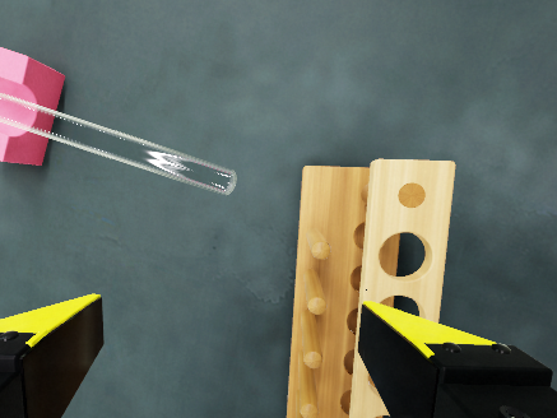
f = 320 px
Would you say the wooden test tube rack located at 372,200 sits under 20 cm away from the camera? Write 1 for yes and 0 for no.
1
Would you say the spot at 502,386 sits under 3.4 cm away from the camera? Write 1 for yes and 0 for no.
0
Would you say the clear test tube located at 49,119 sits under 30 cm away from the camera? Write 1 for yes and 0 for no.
1
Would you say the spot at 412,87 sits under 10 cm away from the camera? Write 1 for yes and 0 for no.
0
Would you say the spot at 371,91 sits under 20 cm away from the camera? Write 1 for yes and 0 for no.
0
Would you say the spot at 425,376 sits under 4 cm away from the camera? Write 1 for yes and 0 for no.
0
